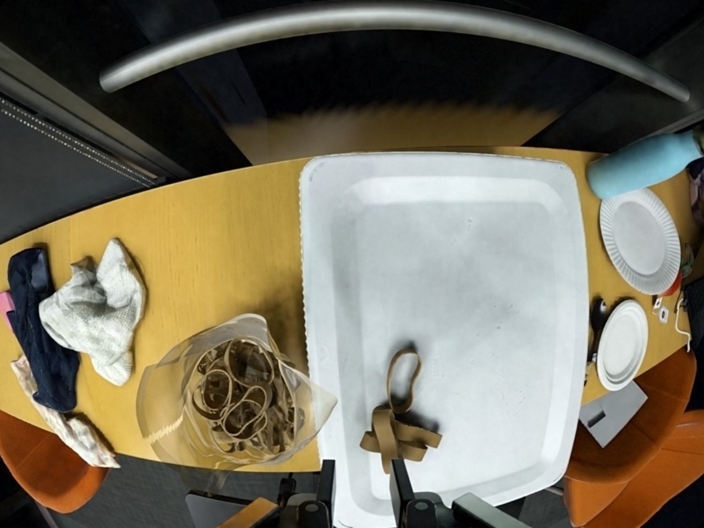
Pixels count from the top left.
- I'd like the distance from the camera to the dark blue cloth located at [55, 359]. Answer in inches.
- Roughly 13.3 in.
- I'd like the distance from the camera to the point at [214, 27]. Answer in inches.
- Roughly 8.4 in.
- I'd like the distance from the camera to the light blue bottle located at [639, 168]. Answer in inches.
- Roughly 10.8 in.
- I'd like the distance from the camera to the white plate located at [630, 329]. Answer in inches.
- Roughly 15.4 in.
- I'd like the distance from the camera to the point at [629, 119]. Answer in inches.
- Roughly 16.6 in.
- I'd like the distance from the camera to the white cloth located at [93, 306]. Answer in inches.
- Roughly 13.2 in.
